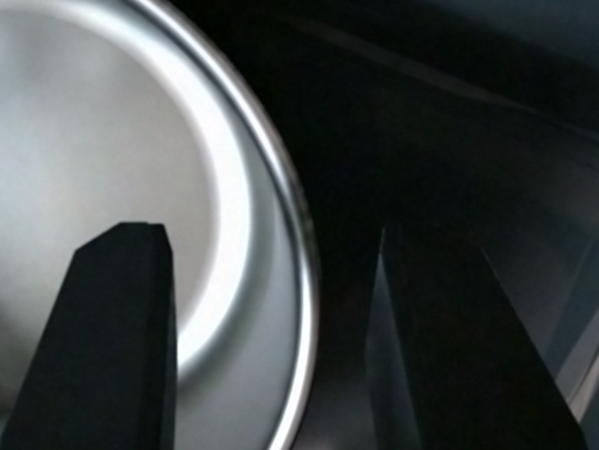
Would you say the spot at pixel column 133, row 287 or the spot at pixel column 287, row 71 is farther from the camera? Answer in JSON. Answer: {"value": "spot at pixel column 287, row 71"}
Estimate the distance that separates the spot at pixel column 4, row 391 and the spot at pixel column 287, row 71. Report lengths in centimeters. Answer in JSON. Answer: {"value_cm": 9.1}
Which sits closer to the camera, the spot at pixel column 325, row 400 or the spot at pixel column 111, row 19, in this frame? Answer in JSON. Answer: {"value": "spot at pixel column 111, row 19"}
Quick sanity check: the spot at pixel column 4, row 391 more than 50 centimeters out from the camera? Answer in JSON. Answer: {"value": false}
